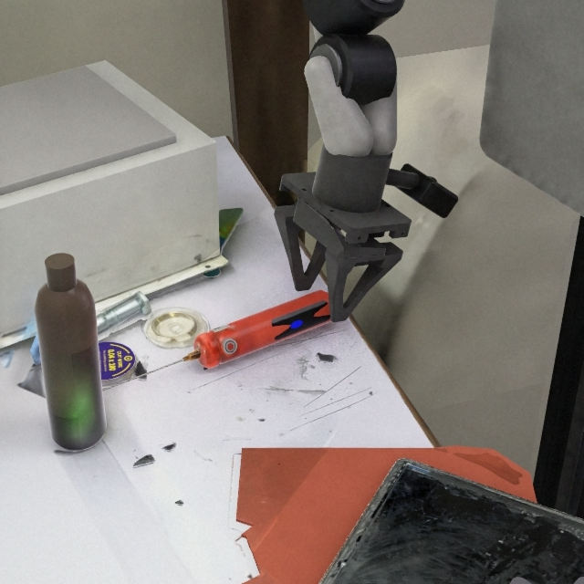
How far is the point at [349, 80] from me, looking through this camera? Answer in millimetres. Digits only. 884
Which is nearer to us in this shot, the point at [355, 568] or the point at [370, 283]? point at [355, 568]
Where along the depth axis is the dark bottle located at [68, 404], counting from the camera? Answer in millimetres. Digits only. 828
Camera-to-point at [437, 474] range? Answer in millimetres. Digits only. 823
What distance separates the point at [75, 323] from the camera? Answer in millimetres. Digits only. 791
